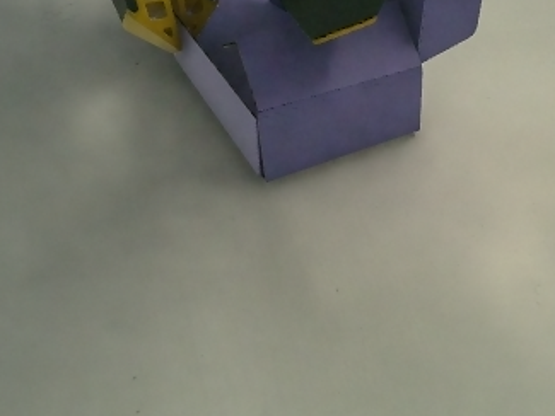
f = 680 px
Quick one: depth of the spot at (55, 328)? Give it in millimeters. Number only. 322
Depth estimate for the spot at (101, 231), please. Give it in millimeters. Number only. 364
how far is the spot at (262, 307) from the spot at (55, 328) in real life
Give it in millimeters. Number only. 88
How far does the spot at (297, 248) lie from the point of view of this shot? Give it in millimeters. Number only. 345
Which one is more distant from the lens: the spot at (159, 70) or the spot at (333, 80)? spot at (159, 70)
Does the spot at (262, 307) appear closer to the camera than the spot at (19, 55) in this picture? Yes.
